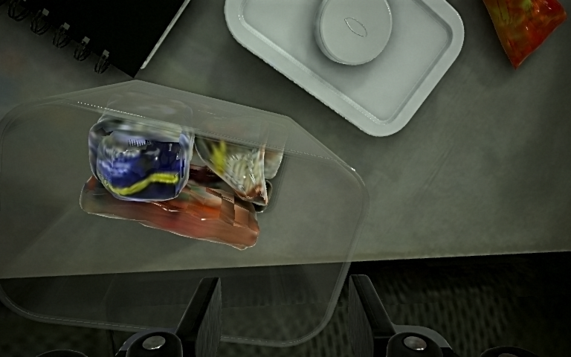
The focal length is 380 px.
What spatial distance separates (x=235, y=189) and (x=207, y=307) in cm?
17.6

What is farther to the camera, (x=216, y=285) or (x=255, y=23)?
(x=255, y=23)

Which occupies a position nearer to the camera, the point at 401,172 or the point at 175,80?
the point at 175,80

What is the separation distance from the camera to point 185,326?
0.098m

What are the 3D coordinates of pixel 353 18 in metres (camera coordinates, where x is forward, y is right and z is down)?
(0.248, 0.044, -0.104)

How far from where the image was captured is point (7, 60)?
10.71 inches

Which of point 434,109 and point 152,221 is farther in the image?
point 434,109

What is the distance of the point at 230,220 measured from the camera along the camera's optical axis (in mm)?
257

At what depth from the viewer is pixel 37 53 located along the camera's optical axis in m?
0.273

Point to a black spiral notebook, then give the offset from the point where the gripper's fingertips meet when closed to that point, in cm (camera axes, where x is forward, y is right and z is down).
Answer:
(137,30), offset (12.4, -9.9, -14.2)

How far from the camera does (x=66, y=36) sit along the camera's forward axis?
0.270 metres

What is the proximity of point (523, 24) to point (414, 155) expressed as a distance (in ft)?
0.414

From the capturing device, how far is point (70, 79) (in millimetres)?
282

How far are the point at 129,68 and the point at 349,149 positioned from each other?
0.604ft

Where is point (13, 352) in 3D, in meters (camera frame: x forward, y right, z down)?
(0.430, -0.307, 0.195)

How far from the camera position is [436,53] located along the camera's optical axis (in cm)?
27.9

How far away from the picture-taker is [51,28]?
0.884 feet

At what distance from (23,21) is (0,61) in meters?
0.033
